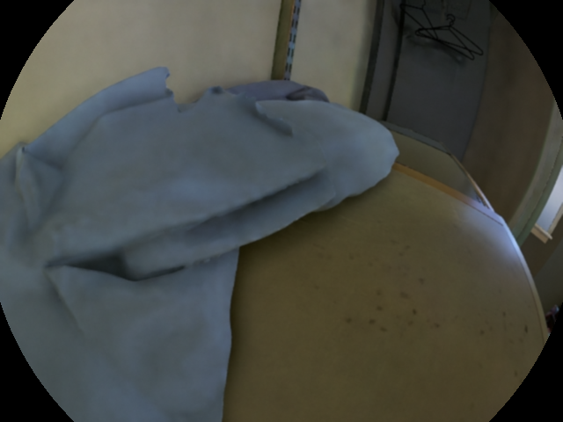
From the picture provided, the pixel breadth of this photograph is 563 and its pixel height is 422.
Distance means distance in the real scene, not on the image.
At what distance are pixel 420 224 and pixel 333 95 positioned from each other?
0.568 meters

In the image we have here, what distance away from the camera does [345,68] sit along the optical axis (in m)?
0.536

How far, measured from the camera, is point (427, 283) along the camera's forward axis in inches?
3.43

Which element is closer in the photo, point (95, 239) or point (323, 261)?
point (95, 239)

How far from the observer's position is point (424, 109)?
102.3 cm

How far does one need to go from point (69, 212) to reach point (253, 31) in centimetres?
36.9

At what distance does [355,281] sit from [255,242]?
0.178ft

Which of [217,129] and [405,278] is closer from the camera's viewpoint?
[405,278]

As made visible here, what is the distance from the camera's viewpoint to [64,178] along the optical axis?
9.2 centimetres

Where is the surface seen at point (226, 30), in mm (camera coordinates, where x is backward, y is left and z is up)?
(-219, 85, 279)

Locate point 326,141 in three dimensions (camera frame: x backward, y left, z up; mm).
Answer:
(-135, -32, 49)

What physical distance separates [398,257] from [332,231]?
44 millimetres

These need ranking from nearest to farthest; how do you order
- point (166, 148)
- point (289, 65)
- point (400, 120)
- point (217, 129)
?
point (166, 148), point (217, 129), point (289, 65), point (400, 120)

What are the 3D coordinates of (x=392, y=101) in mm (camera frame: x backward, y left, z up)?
(-1145, -784, 772)

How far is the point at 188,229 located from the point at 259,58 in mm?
363

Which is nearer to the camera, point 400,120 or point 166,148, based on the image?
point 166,148

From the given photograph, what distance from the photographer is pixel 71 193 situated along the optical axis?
80 mm

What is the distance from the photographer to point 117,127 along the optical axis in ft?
0.350

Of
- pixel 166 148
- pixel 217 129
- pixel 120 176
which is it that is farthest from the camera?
pixel 217 129

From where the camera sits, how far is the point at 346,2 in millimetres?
362

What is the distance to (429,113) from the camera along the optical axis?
1012 millimetres

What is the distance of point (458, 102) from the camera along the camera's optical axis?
32.95 inches
